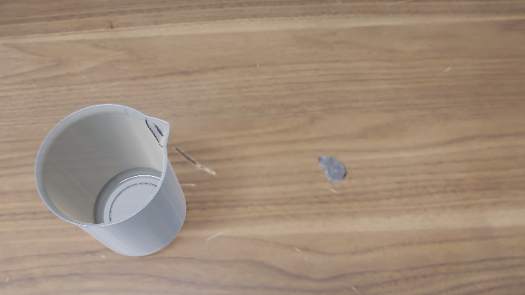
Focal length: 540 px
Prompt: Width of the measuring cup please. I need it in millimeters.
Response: ~76 millimetres.

